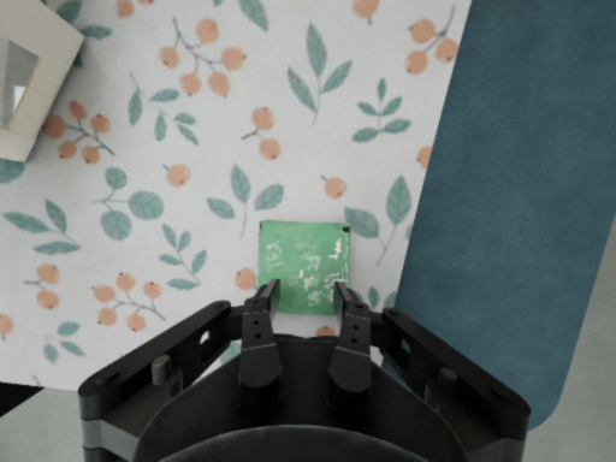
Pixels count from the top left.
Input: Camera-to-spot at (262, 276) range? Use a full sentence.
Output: In this image, the depth of the spot at (262, 276) is roughly 0.187 meters.
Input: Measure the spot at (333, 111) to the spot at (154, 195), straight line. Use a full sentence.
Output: Going straight from the spot at (333, 111) to the spot at (154, 195) covers 0.194 meters.
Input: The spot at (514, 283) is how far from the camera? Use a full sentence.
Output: The range from the camera to the spot at (514, 283) is 0.190 meters.
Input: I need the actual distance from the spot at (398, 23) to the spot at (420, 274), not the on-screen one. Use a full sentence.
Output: The spot at (398, 23) and the spot at (420, 274) sit about 0.238 meters from each other.
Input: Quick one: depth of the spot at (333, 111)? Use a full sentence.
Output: The spot at (333, 111) appears at a camera distance of 0.172 meters.
